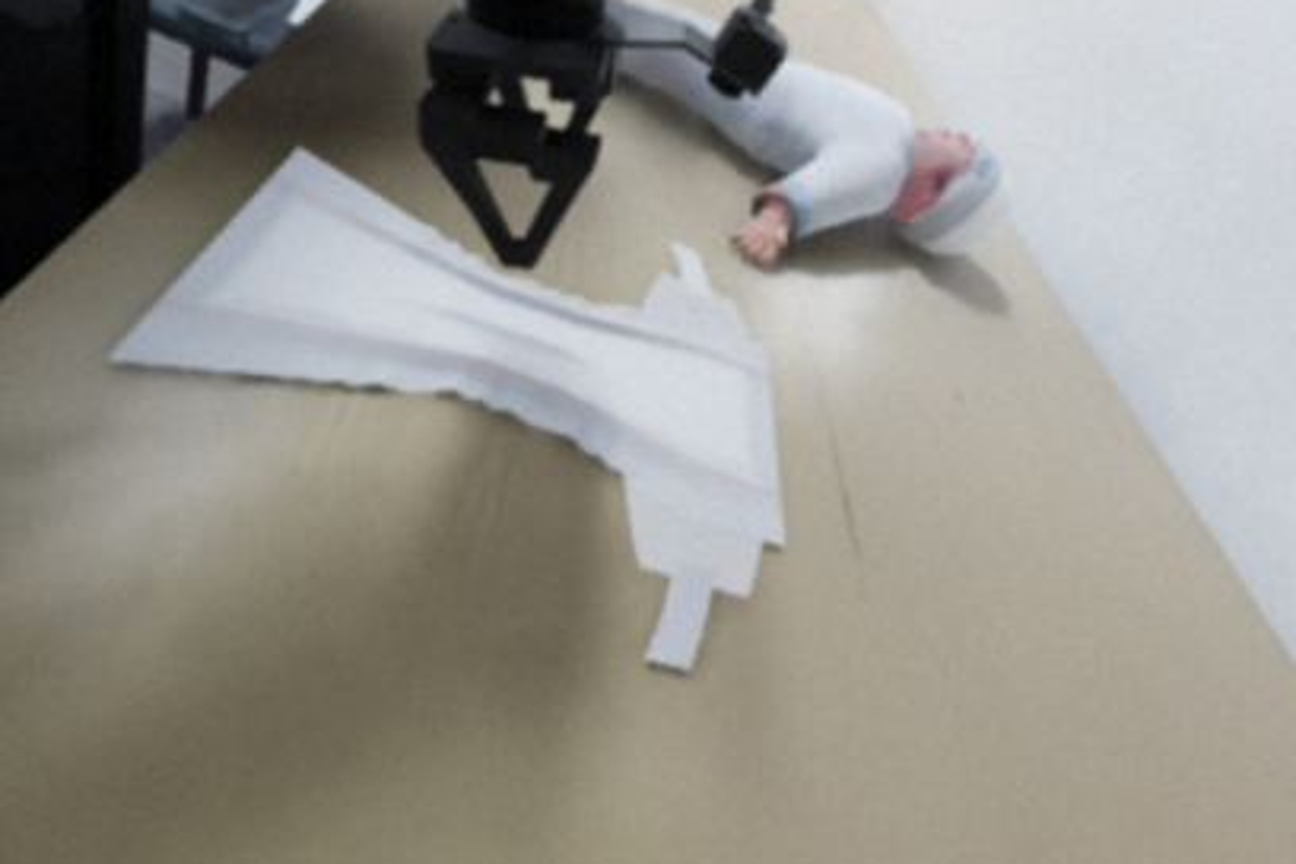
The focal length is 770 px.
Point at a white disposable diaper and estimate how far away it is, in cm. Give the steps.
Location: (300, 281)
Edge pixels: (239, 213), (781, 517)
Apparent span = sqrt((781 - 239)^2 + (517 - 213)^2) = 621 px
Real span: about 32.9 cm
Depth = focal length * real span / apparent span = 770 * 32.9 / 621 = 40.8 cm
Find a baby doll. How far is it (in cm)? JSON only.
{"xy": [843, 166], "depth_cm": 67.4}
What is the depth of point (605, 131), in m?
0.667
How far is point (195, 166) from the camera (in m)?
0.413
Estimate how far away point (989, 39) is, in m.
1.246
